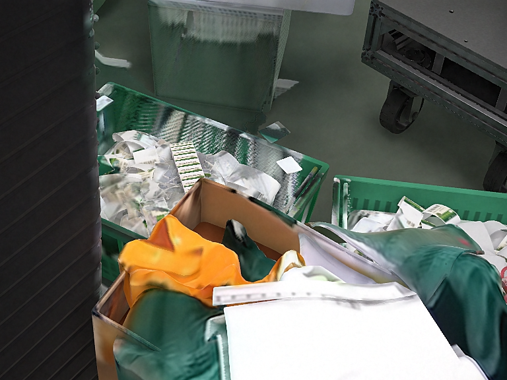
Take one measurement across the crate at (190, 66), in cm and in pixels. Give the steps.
True size ≈ 35.1 cm
Opposite edges: (151, 46), (281, 61)
Apparent size = sqrt((281 - 151)^2 + (61 - 46)^2) = 131 px
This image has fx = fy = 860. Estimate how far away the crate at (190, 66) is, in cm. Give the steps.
Depth = focal length * true size / apparent size = 860 * 35.1 / 131 = 230.4 cm
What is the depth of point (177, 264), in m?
1.242
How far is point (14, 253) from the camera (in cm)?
103.5
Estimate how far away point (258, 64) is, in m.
2.225
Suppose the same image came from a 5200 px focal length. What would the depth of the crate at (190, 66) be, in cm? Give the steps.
Depth = focal length * true size / apparent size = 5200 * 35.1 / 131 = 1393.3 cm
